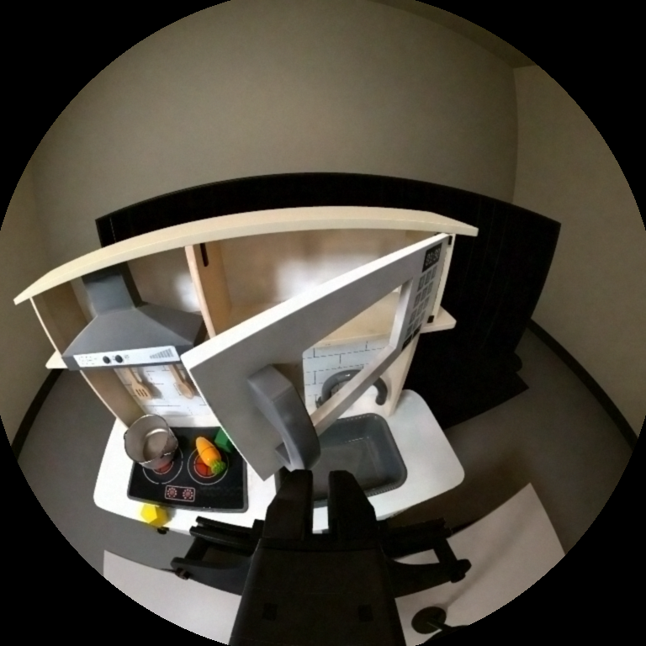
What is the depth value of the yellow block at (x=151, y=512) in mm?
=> approx. 222 millimeters
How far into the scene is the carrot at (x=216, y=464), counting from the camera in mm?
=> approx. 329 millimeters
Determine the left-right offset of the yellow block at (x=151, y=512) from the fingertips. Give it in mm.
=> 293 millimeters to the left
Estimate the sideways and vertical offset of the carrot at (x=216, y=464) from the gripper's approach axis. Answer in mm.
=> 189 millimeters to the left, then 176 millimeters down
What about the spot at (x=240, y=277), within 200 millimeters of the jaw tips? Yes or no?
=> no
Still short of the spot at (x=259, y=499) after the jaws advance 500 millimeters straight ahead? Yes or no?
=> no
